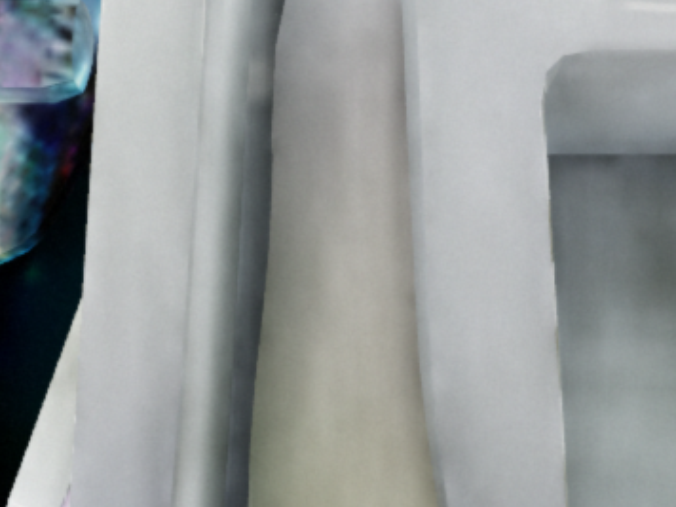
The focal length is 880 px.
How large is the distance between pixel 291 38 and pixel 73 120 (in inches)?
5.25

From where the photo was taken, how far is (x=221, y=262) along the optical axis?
0.111 m

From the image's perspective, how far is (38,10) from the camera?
21.7cm

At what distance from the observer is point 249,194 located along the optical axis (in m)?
0.120

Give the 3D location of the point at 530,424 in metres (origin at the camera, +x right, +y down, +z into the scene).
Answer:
(0.019, 0.017, 0.090)

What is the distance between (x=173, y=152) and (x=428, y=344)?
3.4 centimetres

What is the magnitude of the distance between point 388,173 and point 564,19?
0.026 meters

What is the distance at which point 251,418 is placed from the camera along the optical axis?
11.5 cm

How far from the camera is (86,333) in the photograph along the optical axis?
9.0 cm

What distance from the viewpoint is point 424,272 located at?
0.094m

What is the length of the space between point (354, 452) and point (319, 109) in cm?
4.3

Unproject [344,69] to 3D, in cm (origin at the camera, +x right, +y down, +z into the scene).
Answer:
(0.1, -2.3, 10.8)

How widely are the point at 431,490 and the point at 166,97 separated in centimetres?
5.0

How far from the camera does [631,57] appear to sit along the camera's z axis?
0.100 m

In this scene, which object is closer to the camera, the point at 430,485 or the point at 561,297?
the point at 430,485

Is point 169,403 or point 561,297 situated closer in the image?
point 169,403

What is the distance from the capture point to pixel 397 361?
9.6 cm

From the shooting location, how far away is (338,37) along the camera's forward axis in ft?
0.361

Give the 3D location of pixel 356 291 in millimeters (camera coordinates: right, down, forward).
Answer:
(2, 4, 100)
